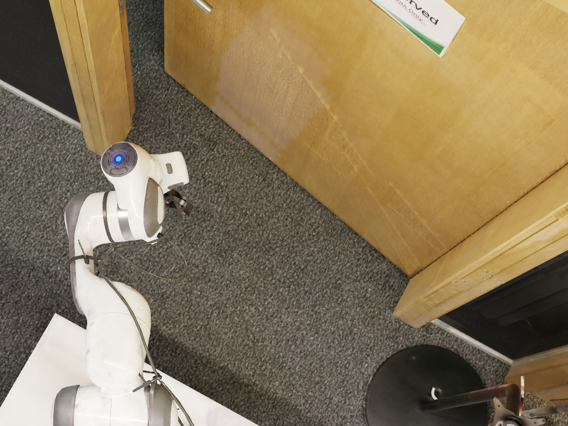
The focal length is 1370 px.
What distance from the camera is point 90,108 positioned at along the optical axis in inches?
131.36

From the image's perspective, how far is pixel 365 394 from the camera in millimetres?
3799

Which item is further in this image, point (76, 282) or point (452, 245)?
point (452, 245)

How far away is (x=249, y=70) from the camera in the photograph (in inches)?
129.41

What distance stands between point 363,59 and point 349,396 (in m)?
1.397

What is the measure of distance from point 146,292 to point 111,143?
43.5 centimetres

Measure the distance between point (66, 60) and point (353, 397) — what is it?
4.426 feet

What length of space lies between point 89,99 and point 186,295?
0.779m

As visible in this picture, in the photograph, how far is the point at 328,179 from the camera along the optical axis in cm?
361.6

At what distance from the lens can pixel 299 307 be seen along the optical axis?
12.578 feet

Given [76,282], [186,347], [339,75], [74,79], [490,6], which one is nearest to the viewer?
[490,6]

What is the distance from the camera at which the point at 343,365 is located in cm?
381.5

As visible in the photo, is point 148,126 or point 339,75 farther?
point 148,126

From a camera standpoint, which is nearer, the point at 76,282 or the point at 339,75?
the point at 76,282

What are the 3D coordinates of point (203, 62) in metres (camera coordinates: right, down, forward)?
(-0.209, -0.389, 3.539)

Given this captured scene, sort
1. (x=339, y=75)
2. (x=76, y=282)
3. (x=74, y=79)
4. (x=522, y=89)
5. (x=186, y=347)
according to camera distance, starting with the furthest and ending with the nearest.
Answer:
(x=186, y=347) → (x=74, y=79) → (x=339, y=75) → (x=76, y=282) → (x=522, y=89)

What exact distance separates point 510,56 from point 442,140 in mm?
565

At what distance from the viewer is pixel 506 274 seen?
277.6cm

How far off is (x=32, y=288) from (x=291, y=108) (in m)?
0.974

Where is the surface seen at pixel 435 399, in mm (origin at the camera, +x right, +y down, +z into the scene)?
(421, 518, 3802)

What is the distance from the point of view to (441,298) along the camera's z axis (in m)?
3.308

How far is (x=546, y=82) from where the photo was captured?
2154 mm

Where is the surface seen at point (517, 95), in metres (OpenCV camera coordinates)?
(0.389, -0.195, 2.275)
